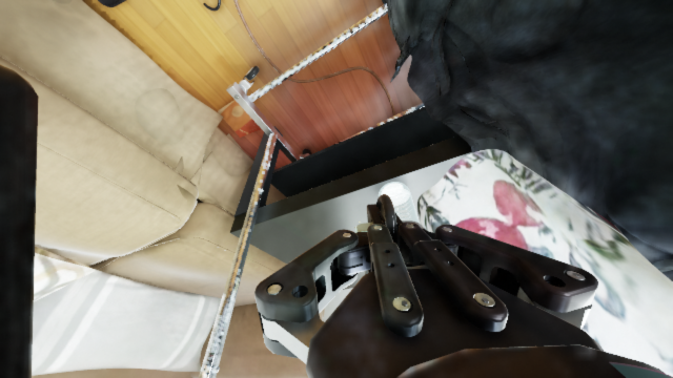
Along the viewing direction, how far away is the spot at 390,33? In cm, please. No need to be exact. Digits only.

62

Say which is more distant from the camera: the metal clothes rack at 217,349 or the spot at 129,83.

spot at 129,83

For this image, determine the depth of the spot at 247,14. In cm, please. No need to be exact. Digits only.

58

Tell me by how much the spot at 553,124 is farther from the camera than the spot at 352,263. In cm, please. No need to be exact. Digits only.

17

Guess how far the spot at 658,277 is from the lens. In cm, please. No need to be exact. Digits only.

17

